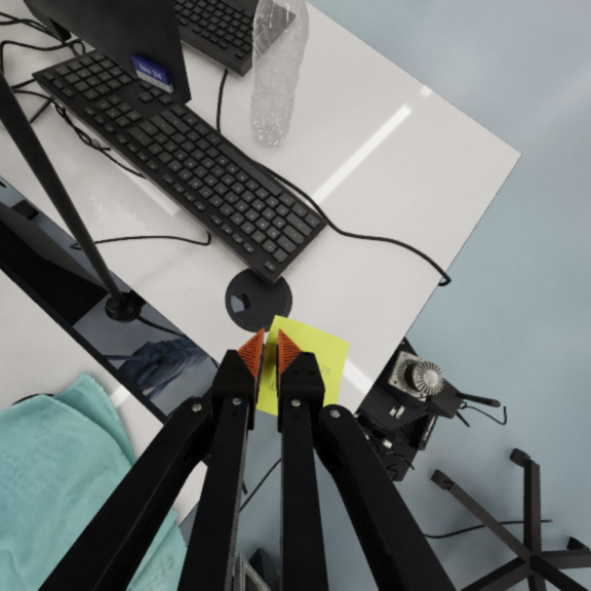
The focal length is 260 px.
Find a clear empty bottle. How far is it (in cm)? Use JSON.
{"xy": [276, 28], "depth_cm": 25.9}
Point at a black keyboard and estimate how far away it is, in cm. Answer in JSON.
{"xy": [194, 172], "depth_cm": 35.4}
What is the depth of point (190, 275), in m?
0.351
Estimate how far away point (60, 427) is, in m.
0.278
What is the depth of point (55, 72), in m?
0.367
